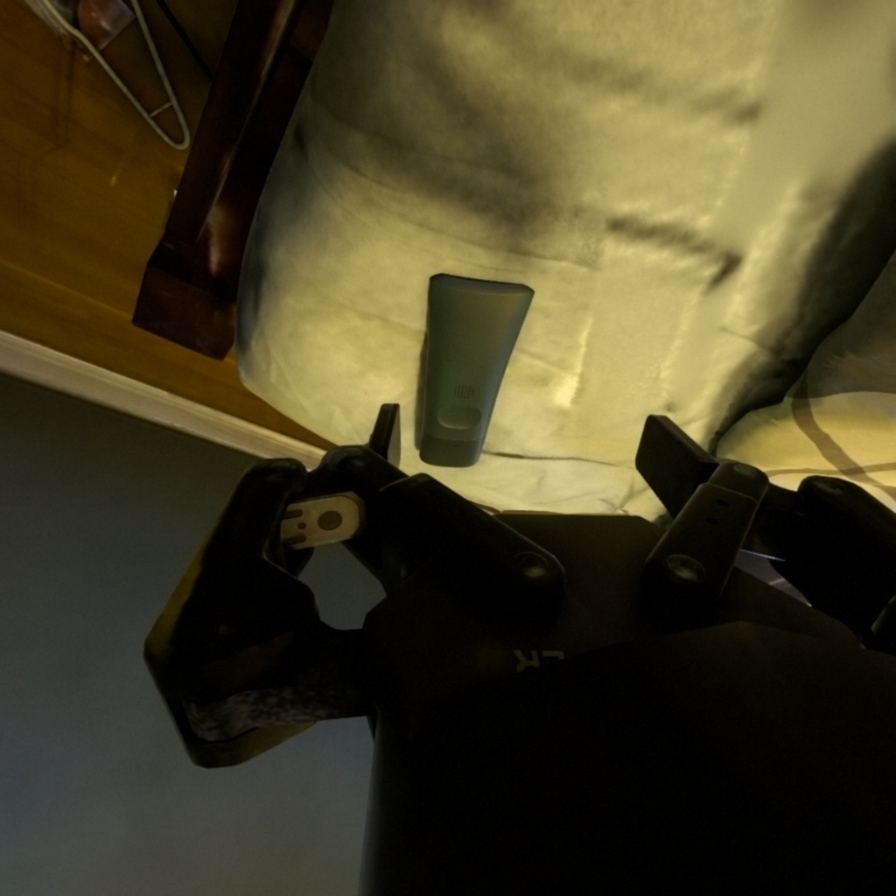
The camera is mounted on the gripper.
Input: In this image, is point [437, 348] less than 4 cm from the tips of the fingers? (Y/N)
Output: N
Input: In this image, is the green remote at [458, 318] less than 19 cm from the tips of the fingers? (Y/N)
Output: Y
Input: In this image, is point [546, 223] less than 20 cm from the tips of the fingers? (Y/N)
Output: Y
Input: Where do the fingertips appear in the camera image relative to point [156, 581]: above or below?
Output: above
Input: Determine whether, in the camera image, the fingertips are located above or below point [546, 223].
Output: below
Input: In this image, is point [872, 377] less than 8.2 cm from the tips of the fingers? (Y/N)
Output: N
